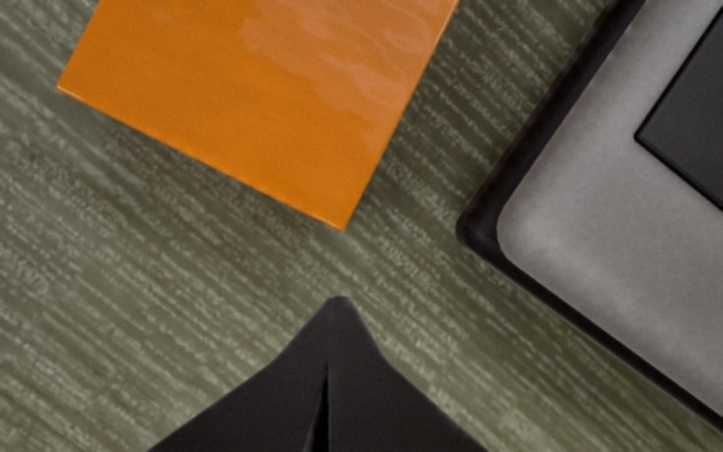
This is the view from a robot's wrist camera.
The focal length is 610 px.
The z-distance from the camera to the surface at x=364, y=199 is 26.7 inches.
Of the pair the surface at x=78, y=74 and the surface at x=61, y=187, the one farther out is the surface at x=61, y=187.
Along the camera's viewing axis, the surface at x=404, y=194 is 27.0 inches out.
